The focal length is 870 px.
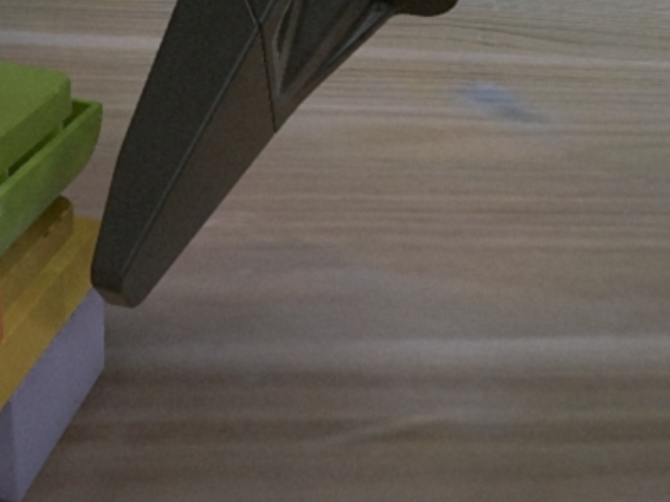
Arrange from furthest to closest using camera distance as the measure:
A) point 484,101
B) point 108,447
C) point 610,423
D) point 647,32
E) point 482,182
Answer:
point 647,32
point 484,101
point 482,182
point 610,423
point 108,447

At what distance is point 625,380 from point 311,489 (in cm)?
6.8

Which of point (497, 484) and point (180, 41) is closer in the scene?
point (180, 41)

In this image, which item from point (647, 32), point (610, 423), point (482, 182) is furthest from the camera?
point (647, 32)

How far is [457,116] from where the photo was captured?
10.68 inches

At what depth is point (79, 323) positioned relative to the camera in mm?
131

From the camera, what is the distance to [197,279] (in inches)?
6.91

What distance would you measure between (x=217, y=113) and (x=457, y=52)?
242mm

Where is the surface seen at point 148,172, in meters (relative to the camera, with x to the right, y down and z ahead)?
(-0.021, -0.009, 0.098)

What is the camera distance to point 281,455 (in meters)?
0.137

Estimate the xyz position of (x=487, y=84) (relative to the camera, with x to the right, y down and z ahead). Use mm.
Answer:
(52, -57, 300)

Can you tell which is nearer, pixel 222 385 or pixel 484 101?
pixel 222 385

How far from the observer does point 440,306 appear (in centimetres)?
17.9

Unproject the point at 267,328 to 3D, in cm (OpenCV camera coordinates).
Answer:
(-1.3, 1.5, 16.5)

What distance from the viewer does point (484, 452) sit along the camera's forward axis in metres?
0.144

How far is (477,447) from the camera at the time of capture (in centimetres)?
14.4

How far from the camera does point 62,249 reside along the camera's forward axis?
12.5 centimetres

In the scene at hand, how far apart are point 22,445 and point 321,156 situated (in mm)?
133

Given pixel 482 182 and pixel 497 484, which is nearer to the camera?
pixel 497 484

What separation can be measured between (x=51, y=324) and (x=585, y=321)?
10.9cm

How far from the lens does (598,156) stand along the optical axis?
0.257 meters

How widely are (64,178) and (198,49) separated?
1.20 inches
